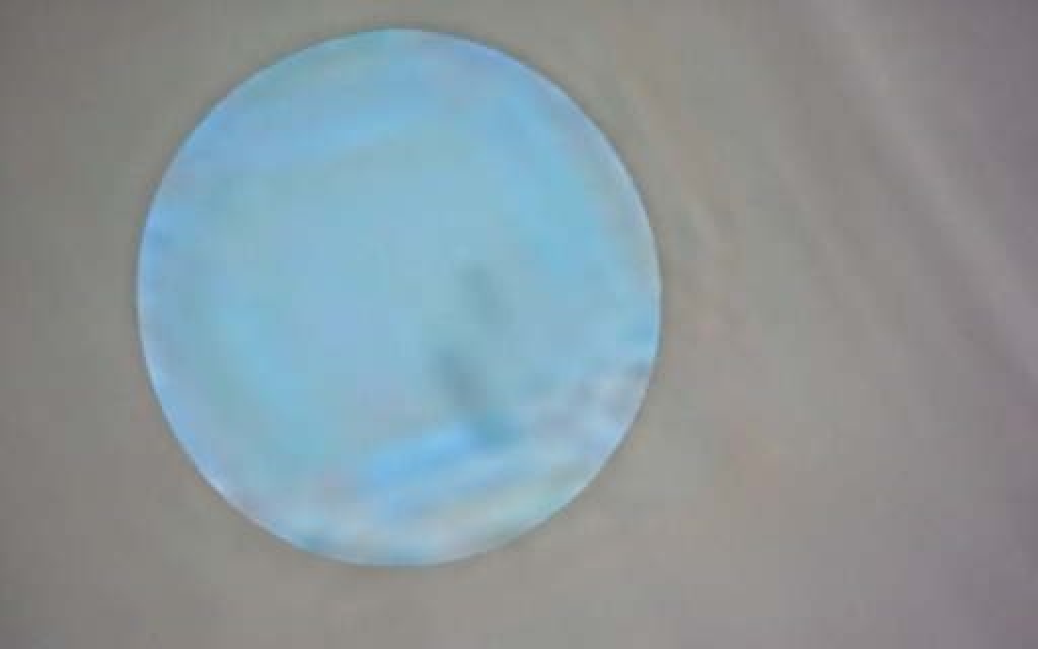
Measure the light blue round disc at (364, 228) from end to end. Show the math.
Real size ~ 7.8 cm
Opposite edges: (279, 58), (518, 537)
Apparent size = sqrt((518 - 279)**2 + (537 - 58)**2) = 535 px
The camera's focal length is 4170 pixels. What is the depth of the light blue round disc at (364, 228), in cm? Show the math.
Depth = focal length * real size / apparent size = 4170 * 7.8 / 535 = 60.8 cm
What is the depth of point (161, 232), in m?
0.603
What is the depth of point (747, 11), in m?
0.612
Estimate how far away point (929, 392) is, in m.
0.605
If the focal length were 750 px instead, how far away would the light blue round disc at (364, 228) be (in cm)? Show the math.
Depth = focal length * real size / apparent size = 750 * 7.8 / 535 = 10.9 cm
